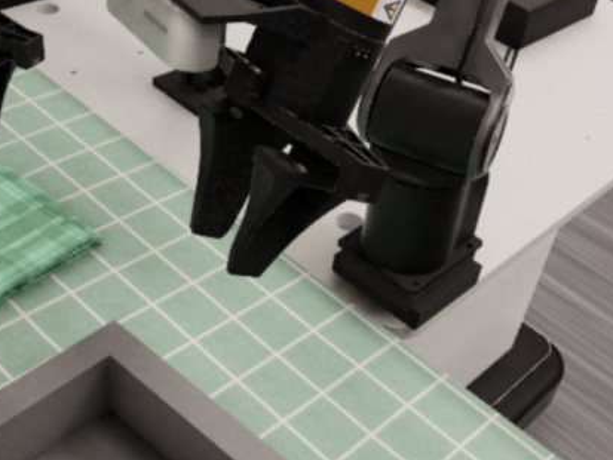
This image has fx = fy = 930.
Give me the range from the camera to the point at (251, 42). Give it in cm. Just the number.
45.9
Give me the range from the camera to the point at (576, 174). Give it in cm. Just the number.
92.1
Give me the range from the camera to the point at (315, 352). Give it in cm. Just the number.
69.1
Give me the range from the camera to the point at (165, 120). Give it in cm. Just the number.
90.0
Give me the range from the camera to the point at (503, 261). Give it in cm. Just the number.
80.5
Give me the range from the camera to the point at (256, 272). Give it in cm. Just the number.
49.1
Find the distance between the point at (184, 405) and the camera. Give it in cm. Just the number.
56.5
